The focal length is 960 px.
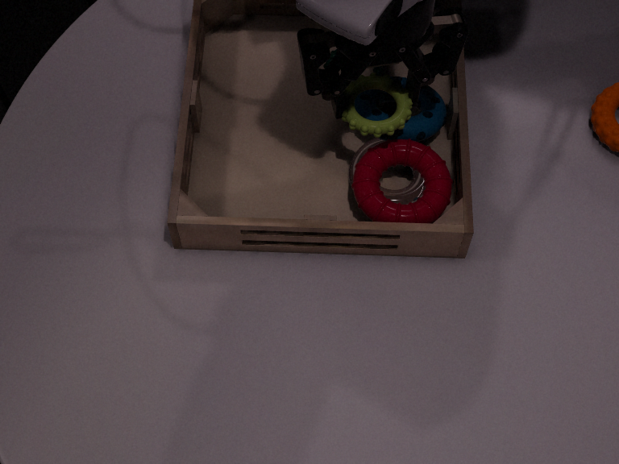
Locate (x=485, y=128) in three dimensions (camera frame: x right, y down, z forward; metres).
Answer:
(0.179, -0.105, 0.981)

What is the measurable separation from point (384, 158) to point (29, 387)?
381 mm

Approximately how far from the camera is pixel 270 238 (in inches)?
34.92

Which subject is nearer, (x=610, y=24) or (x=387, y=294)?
(x=387, y=294)

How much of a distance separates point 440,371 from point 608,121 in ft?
1.022

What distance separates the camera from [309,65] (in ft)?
2.610

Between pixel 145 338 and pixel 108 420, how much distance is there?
0.080 metres

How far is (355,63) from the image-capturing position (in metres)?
0.805

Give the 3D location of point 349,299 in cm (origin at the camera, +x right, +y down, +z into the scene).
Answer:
(3.7, 6.2, 88.9)

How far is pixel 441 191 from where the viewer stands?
887mm

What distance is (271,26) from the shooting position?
3.404ft

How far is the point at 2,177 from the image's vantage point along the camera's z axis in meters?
0.950

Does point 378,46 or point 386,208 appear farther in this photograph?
point 386,208

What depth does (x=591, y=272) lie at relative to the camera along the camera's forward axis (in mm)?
903

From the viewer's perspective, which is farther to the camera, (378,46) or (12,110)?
(12,110)

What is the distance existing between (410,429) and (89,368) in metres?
0.288

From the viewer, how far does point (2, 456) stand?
32.19 inches
